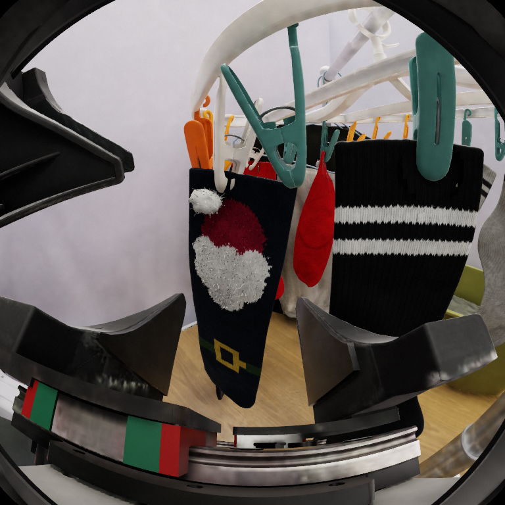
Operator: Whether the red sock at column 312, row 261 is to the gripper's right.
Robot: Yes.
Operator: Robot, how far forward along the tool axis is the point at column 208, row 204 from your fingertips, in meters?
Robot: It's 0.022 m.
Operator: From the TCP, which is closer: the point at column 487, row 269 or the point at column 122, row 256?
Robot: Closest is the point at column 487, row 269.
Operator: How far sideways must you move the gripper to be aligned with the point at column 208, row 204, in meters?
Robot: 0.016 m to the left to line up with the point at column 208, row 204.
Operator: Still short of the red sock at column 312, row 261 after the jaws advance 0.081 m straight ahead?
Robot: Yes.
